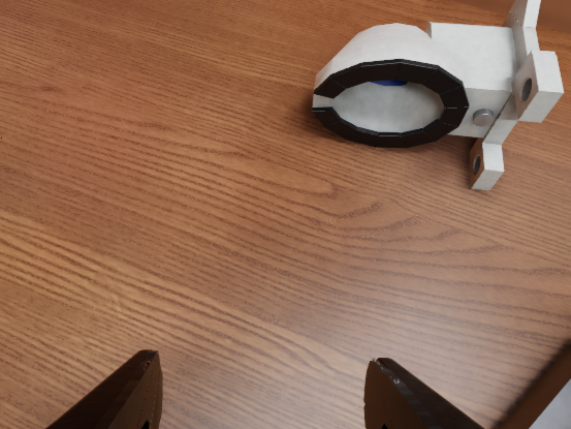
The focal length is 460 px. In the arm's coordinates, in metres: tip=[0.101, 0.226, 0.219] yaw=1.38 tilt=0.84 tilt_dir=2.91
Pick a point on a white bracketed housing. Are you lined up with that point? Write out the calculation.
White bracketed housing: pixel (409, 102)
Spot straight below the gripper: (240, 409)
Offset right in the image ≈ 0.134 m
Offset up in the image ≈ 0.229 m
Image right, in the arm's axes = (cos(yaw), sin(yaw)) = (cos(1.38), sin(1.38)) = (0.190, 0.982)
Image up, in the arm's axes = (-sin(yaw), cos(yaw)) = (-0.982, 0.190)
Move = offset right · image right + offset up · image up = 0.134 · (0.190, 0.982) + 0.229 · (-0.982, 0.190) = (-0.199, 0.175) m
Goal = tip + move = (0.101, 0.226) + (-0.199, 0.175) = (-0.098, 0.401) m
Length of the move = √((-0.199)² + 0.175²) = 0.265 m
Lined up (within 0.02 m)? 0.265 ≥ 0.02, so no
